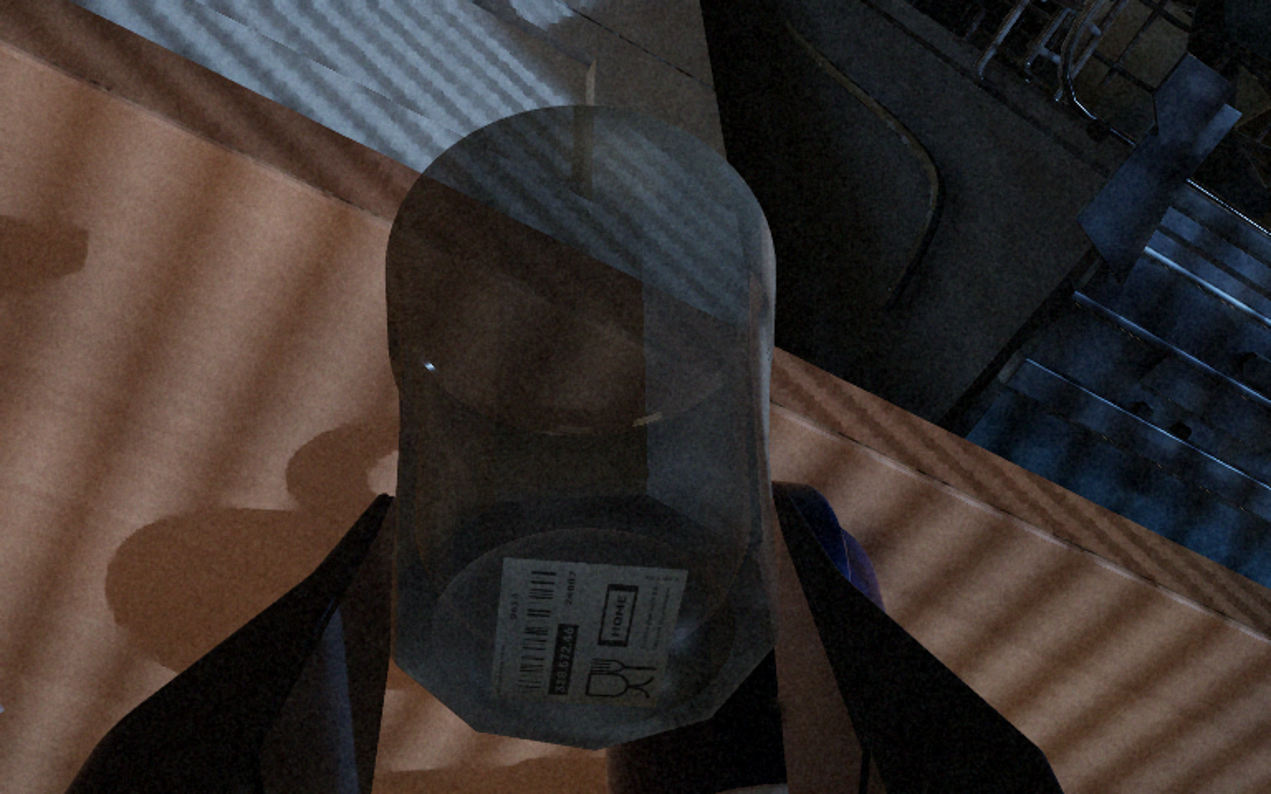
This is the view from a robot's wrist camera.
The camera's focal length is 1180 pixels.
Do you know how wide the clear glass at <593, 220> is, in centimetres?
About 6.3 centimetres.
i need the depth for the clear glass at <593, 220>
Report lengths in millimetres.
About 212 millimetres.
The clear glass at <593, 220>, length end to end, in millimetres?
About 120 millimetres.
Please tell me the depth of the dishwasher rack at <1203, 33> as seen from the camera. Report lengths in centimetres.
About 55.9 centimetres.
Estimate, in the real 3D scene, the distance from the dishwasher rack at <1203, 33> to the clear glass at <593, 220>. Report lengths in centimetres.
About 46.6 centimetres.
